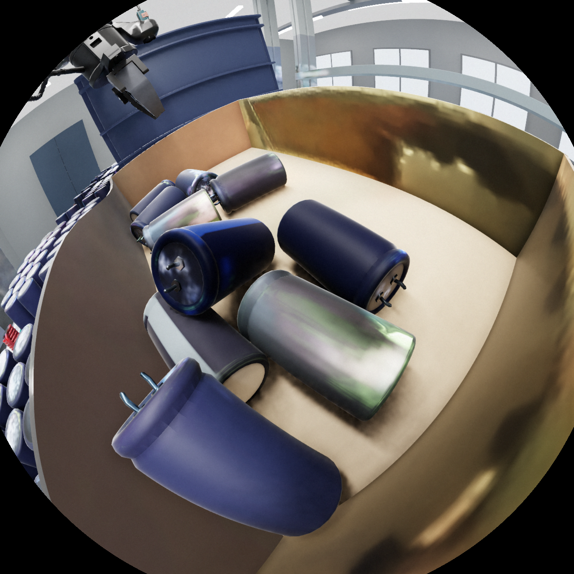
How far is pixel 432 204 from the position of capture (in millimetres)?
137

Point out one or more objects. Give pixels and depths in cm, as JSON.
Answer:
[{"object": "shiny grey-green capacitor", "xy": [313, 350], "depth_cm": 6.5}, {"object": "navy blue capacitor", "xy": [372, 281], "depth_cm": 7.6}, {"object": "purple-blue capacitor", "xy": [198, 424], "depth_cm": 3.6}]

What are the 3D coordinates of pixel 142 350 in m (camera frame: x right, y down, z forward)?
(-0.069, 0.030, 0.086)

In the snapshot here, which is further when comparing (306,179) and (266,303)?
(306,179)

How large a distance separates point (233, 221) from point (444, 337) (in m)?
0.117

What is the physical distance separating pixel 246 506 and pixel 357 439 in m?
0.055

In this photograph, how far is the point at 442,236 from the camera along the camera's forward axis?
0.118m

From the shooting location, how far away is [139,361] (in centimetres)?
7.8

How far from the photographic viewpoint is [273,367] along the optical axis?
0.322 feet

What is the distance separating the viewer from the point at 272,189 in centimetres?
18.4

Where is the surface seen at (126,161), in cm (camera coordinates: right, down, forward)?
(-30.9, -24.3, 29.6)

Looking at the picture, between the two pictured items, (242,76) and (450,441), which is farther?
(242,76)

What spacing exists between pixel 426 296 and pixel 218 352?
0.102 m

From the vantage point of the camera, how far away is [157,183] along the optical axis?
25.3 centimetres

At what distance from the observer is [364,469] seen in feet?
0.203

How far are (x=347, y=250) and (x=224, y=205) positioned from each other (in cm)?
12.4

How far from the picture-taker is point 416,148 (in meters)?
0.116

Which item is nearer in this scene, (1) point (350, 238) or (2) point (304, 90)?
(1) point (350, 238)
